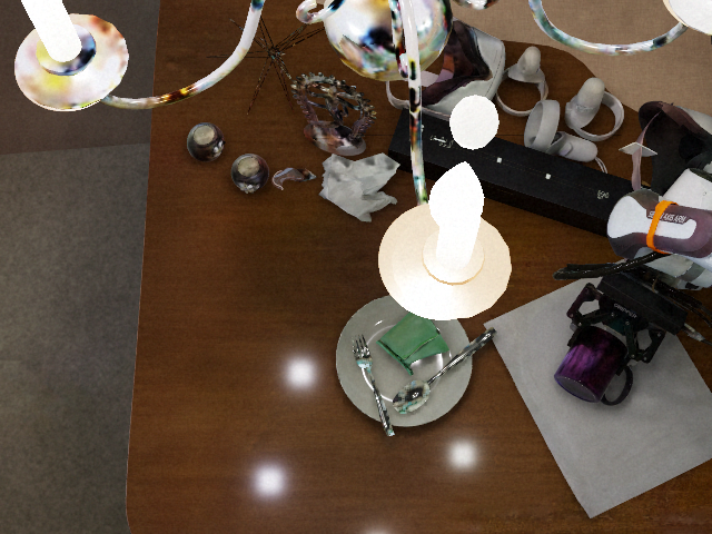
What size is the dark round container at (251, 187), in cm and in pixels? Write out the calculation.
Physical span ≈ 6.4 cm
Opposite edges: (236, 159), (263, 186)
Span in pixels = √((263 − 236)² + (186 − 159)²) = 38 px
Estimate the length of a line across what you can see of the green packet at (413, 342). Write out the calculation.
Physical span ≈ 7.4 cm
Opposite edges: (396, 323), (426, 356)
Span in pixels = √((426 − 396)² + (356 − 323)²) = 45 px
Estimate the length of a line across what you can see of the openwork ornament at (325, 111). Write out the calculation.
Physical span ≈ 12.5 cm
Opposite edges: (297, 102), (367, 126)
Span in pixels = √((367 − 297)² + (126 − 102)²) = 74 px
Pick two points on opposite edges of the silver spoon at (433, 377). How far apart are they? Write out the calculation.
Physical span ≈ 20.4 cm
Opposite edges: (396, 410), (491, 327)
Span in pixels = √((491 − 396)² + (410 − 327)²) = 126 px
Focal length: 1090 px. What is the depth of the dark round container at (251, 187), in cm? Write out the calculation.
Depth = focal length × physical span / span in pixels = 1090 × 6.4 / 38 = 183.6 cm
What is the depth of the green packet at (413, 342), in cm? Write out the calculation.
Depth = focal length × physical span / span in pixels = 1090 × 7.4 / 45 = 179.2 cm
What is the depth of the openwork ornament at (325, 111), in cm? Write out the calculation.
Depth = focal length × physical span / span in pixels = 1090 × 12.5 / 74 = 184.1 cm
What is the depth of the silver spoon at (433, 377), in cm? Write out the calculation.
Depth = focal length × physical span / span in pixels = 1090 × 20.4 / 126 = 176.5 cm
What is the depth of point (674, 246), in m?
1.360
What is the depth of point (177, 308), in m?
1.804
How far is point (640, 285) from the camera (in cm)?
158.2
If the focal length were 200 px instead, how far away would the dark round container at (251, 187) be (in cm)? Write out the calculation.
Depth = focal length × physical span / span in pixels = 200 × 6.4 / 38 = 33.7 cm
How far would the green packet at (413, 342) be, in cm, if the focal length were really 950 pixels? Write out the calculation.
Depth = focal length × physical span / span in pixels = 950 × 7.4 / 45 = 156.2 cm
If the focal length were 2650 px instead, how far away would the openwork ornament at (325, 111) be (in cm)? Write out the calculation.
Depth = focal length × physical span / span in pixels = 2650 × 12.5 / 74 = 447.6 cm
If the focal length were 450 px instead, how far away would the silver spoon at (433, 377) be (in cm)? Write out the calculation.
Depth = focal length × physical span / span in pixels = 450 × 20.4 / 126 = 72.9 cm
